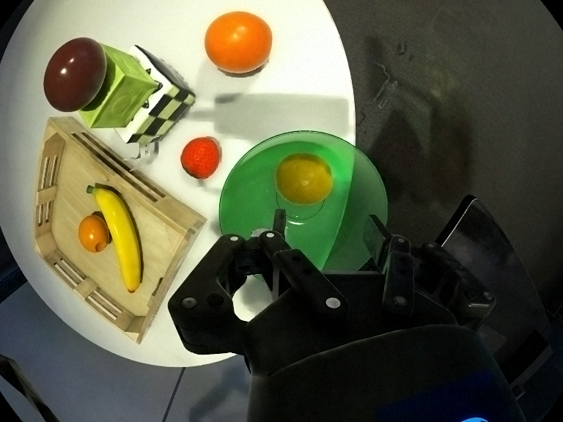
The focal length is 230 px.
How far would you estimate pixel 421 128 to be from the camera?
0.919 metres

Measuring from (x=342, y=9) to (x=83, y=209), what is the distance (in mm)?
1213

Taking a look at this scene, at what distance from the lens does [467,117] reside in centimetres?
87.8

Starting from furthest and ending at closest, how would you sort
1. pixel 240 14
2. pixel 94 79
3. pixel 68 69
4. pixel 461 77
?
pixel 461 77, pixel 240 14, pixel 94 79, pixel 68 69

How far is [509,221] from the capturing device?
1049 millimetres

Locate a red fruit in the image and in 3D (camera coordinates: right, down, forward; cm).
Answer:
[204, 157], at (-8.1, -5.7, 22.8)

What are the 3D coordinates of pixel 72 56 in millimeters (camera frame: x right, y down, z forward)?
(-128, -95, 76)

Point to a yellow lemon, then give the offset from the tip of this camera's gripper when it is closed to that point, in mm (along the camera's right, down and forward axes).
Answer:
(308,184), offset (-7, -32, 44)

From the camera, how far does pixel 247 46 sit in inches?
6.64

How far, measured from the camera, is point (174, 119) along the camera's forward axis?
0.236 meters

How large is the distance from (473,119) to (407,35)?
0.575 m

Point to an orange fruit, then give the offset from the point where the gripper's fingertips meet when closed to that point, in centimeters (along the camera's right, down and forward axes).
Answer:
(89,234), offset (-30.9, 2.6, 8.0)

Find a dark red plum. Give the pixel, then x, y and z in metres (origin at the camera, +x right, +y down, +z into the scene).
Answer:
(81, 76), at (-0.125, -0.084, 0.087)

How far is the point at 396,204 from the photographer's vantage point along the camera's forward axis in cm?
104.2

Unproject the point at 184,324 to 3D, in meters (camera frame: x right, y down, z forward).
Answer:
(-0.034, 0.039, 0.069)

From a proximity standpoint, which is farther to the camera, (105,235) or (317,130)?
(105,235)

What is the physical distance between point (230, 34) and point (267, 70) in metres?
0.080

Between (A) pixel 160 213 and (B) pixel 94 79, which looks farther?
(A) pixel 160 213

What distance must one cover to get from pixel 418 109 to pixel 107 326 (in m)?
1.398

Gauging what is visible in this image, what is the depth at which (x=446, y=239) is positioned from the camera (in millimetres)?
254

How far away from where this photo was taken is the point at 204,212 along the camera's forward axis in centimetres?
28.8
